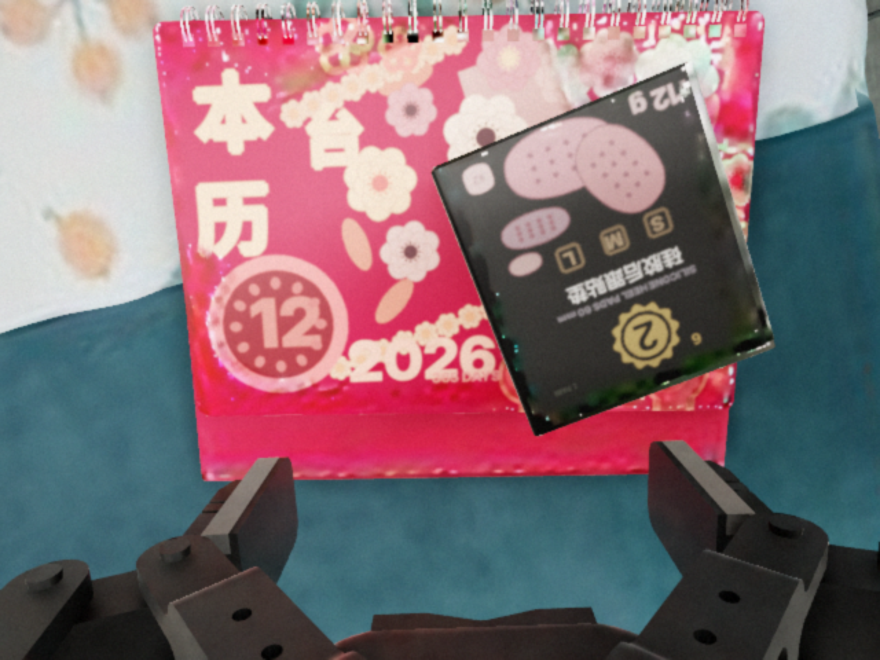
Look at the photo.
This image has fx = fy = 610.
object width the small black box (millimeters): 75
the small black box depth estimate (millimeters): 171
